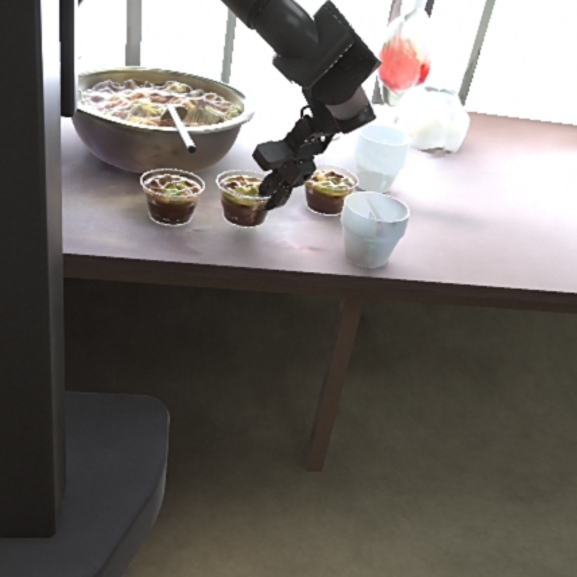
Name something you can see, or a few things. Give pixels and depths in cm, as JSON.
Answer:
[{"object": "white plastic bag", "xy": [434, 116], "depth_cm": 233.7}, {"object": "filled clear container", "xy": [248, 223], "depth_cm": 165.2}]

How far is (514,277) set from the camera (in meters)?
1.734

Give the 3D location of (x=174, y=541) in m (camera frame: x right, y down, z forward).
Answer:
(-0.285, 0.635, 1.834)

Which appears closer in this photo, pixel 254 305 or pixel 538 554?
pixel 538 554

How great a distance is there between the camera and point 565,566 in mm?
1940

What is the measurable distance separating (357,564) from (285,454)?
407 mm

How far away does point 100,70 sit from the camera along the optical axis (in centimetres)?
208.0

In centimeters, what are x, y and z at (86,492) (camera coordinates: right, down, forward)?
(-43.6, 44.3, 158.9)

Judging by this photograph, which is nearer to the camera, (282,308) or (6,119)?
(6,119)

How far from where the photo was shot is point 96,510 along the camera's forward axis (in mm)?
1554

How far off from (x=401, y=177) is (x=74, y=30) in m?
1.228

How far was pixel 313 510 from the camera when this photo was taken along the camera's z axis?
1982 mm

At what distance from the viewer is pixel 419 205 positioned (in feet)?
6.572

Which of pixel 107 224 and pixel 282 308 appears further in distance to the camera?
pixel 282 308

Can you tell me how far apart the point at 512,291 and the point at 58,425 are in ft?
3.398

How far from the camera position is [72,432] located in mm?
1734

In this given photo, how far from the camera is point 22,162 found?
105.0cm

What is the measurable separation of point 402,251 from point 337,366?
0.354m
